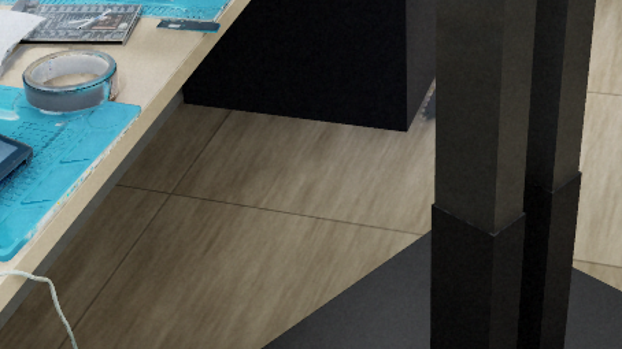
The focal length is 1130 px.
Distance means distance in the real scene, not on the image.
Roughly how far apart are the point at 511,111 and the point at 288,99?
1379 millimetres

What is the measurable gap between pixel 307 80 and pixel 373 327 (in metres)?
0.935

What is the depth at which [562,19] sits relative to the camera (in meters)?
1.087

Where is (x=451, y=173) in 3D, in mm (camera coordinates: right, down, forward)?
(139, -1, 1150)

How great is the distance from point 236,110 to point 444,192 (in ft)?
4.490

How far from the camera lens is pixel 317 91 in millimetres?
2397

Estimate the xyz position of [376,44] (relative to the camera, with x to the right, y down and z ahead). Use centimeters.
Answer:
(12.7, -25.8, 228.6)

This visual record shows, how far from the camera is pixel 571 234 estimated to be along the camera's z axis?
4.147ft

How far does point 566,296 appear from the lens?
51.83 inches

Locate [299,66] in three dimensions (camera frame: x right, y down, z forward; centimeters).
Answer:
(-2.5, -22.5, 237.5)

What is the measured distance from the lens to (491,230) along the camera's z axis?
1146 millimetres

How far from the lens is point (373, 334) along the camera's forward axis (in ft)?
5.055

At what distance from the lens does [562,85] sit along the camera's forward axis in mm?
1126

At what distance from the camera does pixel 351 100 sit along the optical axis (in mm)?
2382

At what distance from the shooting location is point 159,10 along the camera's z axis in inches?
48.82
